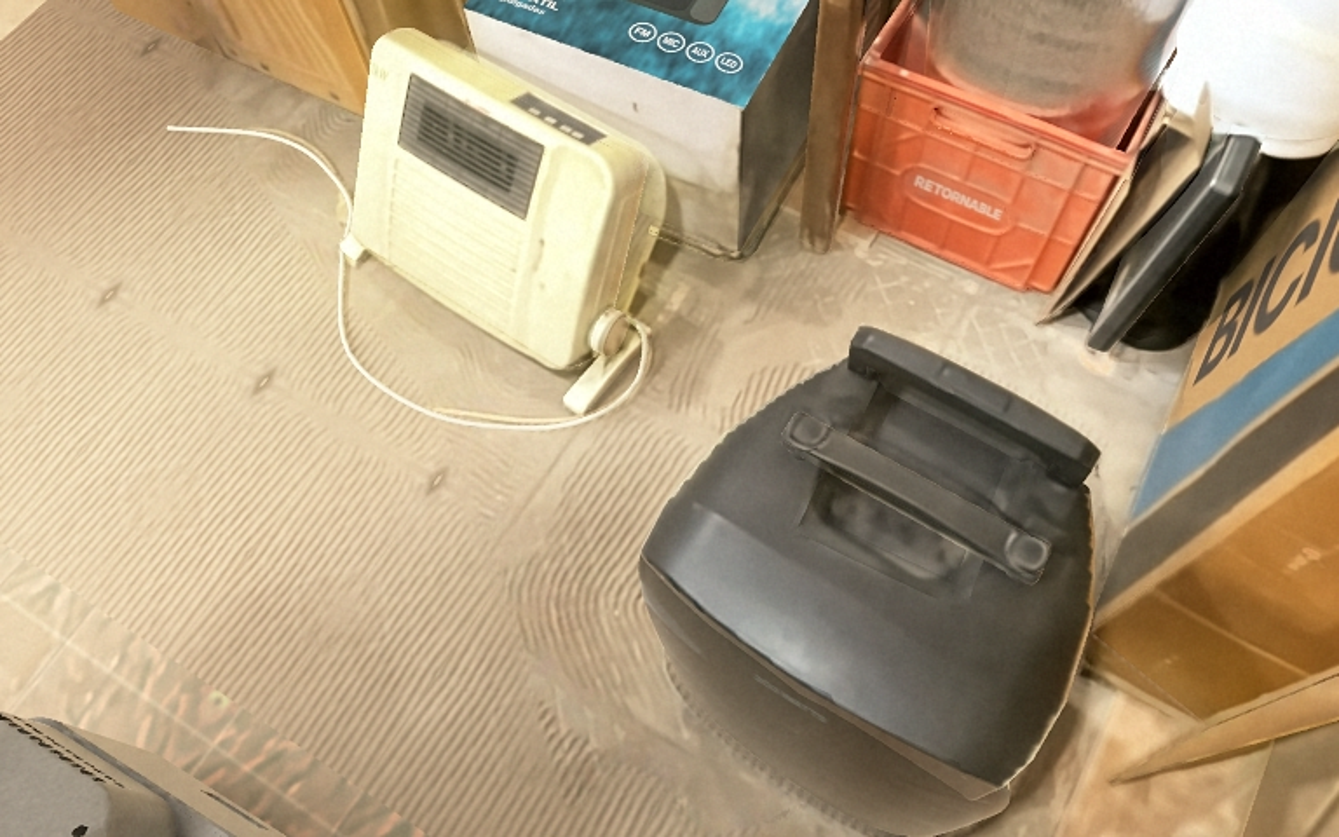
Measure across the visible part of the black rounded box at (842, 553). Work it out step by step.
Real size ≈ 32.8 cm
Endpoints: (693, 468), (1072, 684)
Size in pixels = √((1072 - 693)² + (684 - 468)²) = 436 px
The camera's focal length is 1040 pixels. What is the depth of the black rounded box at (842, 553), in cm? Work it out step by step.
Depth = focal length · real size / size in pixels = 1040 · 32.8 / 436 = 78.2 cm
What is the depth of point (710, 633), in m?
0.801
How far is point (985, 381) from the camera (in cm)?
78.9
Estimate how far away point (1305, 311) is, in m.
0.955
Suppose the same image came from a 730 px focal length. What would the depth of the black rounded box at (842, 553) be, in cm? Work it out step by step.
Depth = focal length · real size / size in pixels = 730 · 32.8 / 436 = 54.9 cm
